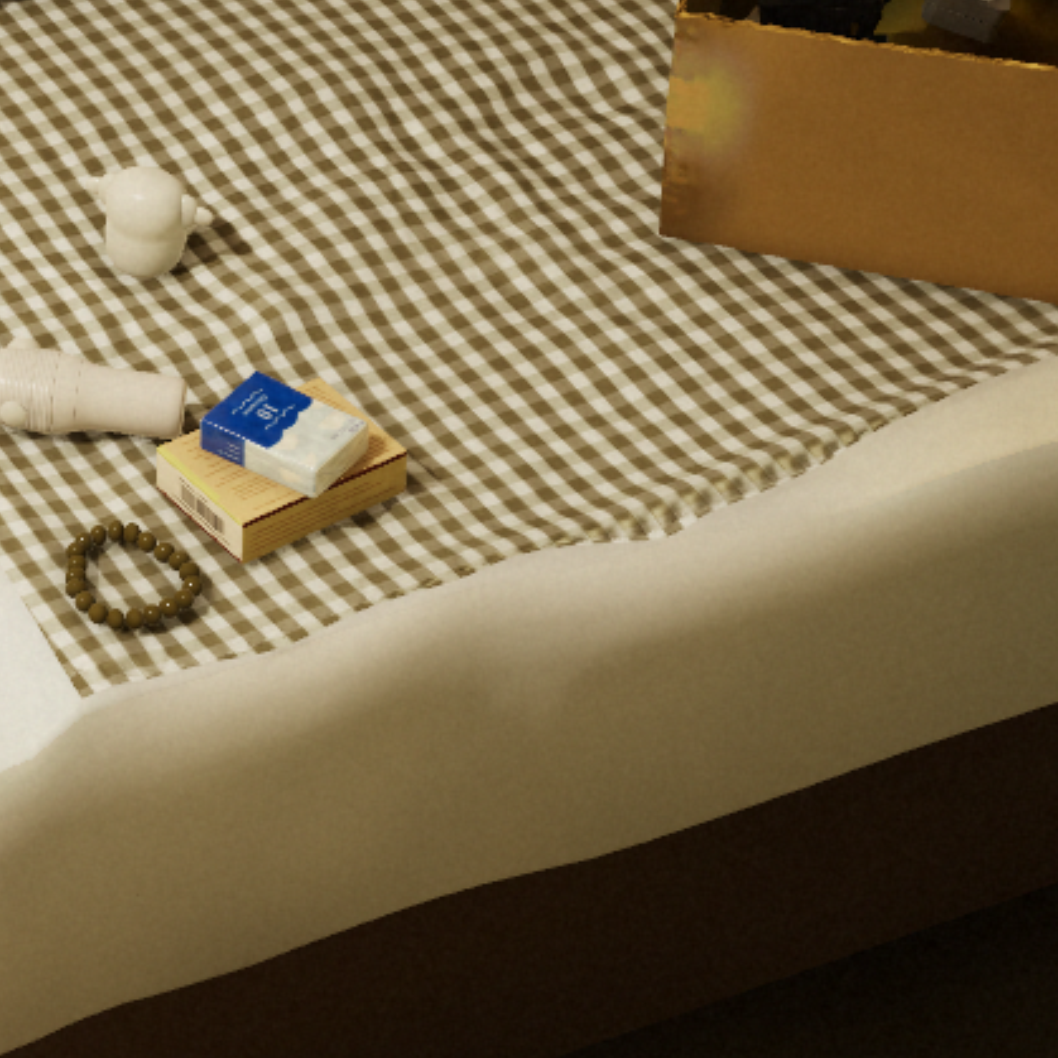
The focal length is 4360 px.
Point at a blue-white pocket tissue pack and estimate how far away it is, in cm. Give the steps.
Pixel: (309, 463)
Opposite edges: (217, 404), (350, 467)
Size in the image = √((350 − 217)² + (467 − 404)²) = 147 px
Real size ≈ 7.6 cm
Depth = focal length × real size / size in the image = 4360 × 7.6 / 147 = 225.4 cm
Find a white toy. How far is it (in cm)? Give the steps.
Pixel: (152, 236)
Opposite edges: (139, 166), (171, 269)
Size in the image = √((171 − 139)² + (269 − 166)²) = 108 px
Real size ≈ 6.2 cm
Depth = focal length × real size / size in the image = 4360 × 6.2 / 108 = 250.3 cm
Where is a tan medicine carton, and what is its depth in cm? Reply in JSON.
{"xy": [243, 526], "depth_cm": 221.7}
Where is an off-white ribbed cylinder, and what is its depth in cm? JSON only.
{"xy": [59, 402], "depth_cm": 229.5}
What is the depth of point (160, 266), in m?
2.413
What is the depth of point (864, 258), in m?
2.405
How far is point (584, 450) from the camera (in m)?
2.305
